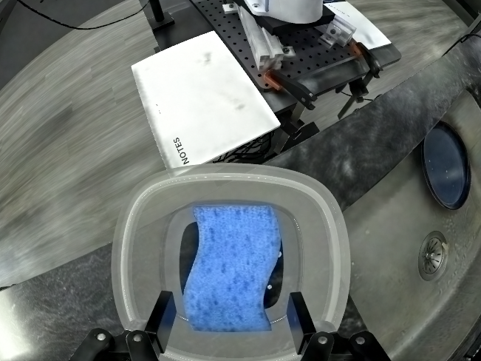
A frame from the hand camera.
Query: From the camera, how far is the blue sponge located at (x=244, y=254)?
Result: 16.4 cm
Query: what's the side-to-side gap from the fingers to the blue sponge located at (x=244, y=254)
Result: 1.1 cm right
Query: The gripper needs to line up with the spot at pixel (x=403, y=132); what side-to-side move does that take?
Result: 22.6 cm right
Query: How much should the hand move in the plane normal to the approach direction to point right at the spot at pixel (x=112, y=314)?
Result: 13.0 cm left; 8.3 cm down
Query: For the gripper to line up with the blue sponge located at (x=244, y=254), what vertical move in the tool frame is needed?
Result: 0.8 cm up
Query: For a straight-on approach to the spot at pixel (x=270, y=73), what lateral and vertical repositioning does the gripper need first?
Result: 6.6 cm right; 21.4 cm up
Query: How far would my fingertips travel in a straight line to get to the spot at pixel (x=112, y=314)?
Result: 15.7 cm
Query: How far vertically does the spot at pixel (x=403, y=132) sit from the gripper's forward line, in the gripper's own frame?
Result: 11.2 cm up
